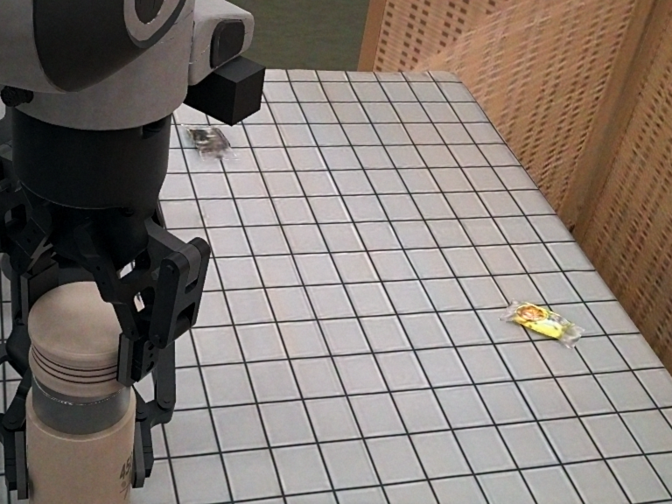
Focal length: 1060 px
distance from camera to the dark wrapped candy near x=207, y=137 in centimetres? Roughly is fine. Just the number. 114
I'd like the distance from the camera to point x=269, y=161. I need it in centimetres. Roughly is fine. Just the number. 114
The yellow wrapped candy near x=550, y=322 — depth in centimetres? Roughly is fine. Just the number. 97
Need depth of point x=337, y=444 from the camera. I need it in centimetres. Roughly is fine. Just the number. 82
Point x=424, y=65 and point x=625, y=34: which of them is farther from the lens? point x=424, y=65
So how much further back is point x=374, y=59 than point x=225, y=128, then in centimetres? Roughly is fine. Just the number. 66
